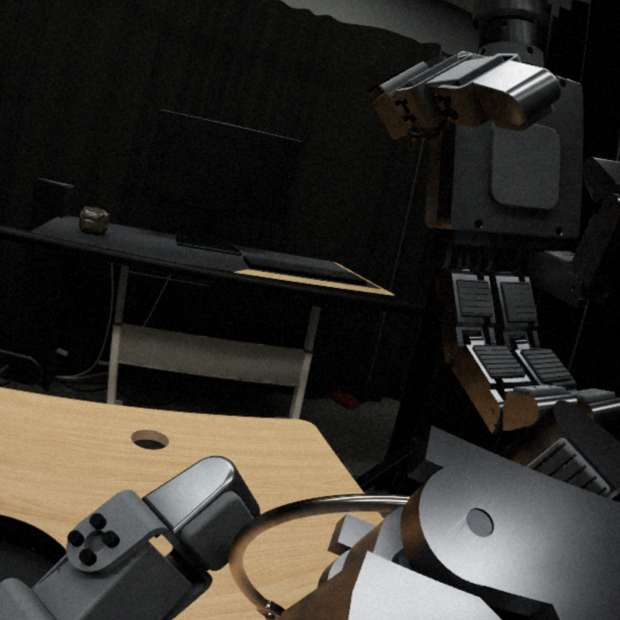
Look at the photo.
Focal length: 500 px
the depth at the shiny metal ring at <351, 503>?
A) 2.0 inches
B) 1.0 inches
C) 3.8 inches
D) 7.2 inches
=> C) 3.8 inches
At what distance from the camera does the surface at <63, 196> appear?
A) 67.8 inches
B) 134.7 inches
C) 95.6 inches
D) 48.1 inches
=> A) 67.8 inches
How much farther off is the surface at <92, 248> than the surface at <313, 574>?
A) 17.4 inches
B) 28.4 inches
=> B) 28.4 inches
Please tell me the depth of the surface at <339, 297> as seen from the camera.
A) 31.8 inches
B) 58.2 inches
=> B) 58.2 inches
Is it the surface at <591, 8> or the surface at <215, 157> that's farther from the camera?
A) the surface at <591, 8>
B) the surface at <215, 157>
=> B) the surface at <215, 157>
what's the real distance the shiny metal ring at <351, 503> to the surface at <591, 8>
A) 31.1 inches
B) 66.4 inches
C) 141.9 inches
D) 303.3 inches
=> B) 66.4 inches
